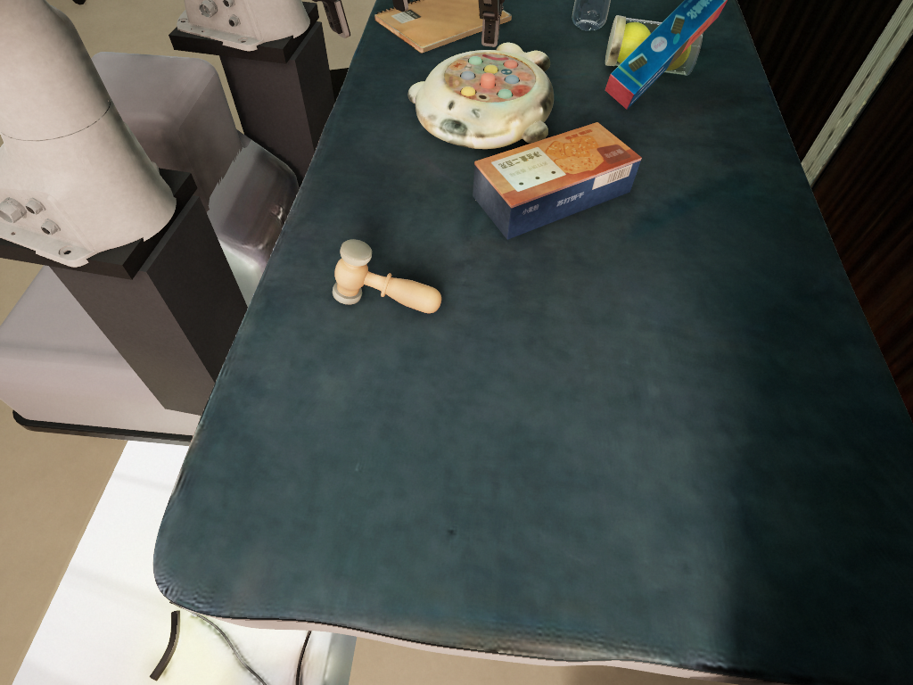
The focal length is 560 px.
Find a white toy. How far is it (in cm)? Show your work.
Pixel: (506, 78)
Edge pixels: (415, 107), (552, 88)
Size in pixels = √((552 - 415)² + (107 - 88)²) = 138 px
True size ≈ 20.7 cm
Distance from the camera = focal length × true size / size in pixels = 560 × 20.7 / 138 = 84.0 cm
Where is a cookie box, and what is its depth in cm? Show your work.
Pixel: (686, 21)
Edge pixels: (652, 31), (678, 57)
Size in pixels = √((678 - 652)² + (57 - 31)²) = 37 px
True size ≈ 5.9 cm
Distance from the camera = focal length × true size / size in pixels = 560 × 5.9 / 37 = 89.3 cm
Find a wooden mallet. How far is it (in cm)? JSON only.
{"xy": [349, 274], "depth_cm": 60.8}
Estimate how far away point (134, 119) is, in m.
0.804
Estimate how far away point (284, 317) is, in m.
0.636
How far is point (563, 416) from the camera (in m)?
0.571
